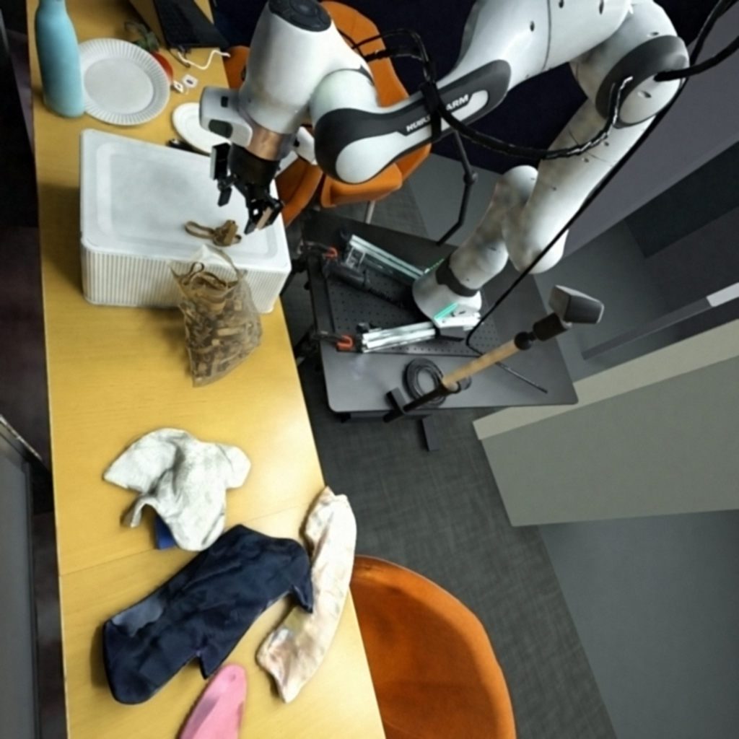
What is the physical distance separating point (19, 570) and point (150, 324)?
450 millimetres

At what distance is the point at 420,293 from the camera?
1.067 m

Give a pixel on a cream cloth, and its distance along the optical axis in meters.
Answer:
(337, 535), 0.786 meters

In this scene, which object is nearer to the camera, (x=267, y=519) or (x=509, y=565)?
(x=267, y=519)

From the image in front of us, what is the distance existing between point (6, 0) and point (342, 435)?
223.5 cm

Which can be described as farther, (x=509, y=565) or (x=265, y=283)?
(x=509, y=565)

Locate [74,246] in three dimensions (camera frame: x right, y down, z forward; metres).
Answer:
(-0.586, -0.244, 0.783)

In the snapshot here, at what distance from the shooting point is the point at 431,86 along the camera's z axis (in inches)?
18.36

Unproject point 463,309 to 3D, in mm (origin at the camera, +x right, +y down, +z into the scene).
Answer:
(258, -165, 1079)

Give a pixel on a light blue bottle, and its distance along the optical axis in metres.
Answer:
(58,30), 0.737 metres

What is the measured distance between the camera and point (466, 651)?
867 millimetres

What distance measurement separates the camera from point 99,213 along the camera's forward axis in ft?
2.193

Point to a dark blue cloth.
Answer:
[198, 605]

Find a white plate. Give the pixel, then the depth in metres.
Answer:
[115,72], 0.951 metres

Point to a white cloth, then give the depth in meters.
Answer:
[196, 483], 0.675 meters

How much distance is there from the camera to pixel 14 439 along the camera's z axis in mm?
647

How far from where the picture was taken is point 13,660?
0.503 metres

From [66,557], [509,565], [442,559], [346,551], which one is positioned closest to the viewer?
[66,557]

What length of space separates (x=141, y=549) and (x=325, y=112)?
2.358ft

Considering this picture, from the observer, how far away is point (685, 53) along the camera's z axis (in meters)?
0.484

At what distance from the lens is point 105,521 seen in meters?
0.644

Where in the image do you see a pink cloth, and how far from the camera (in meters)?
(213, 716), 0.607 meters

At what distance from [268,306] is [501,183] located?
0.592 metres
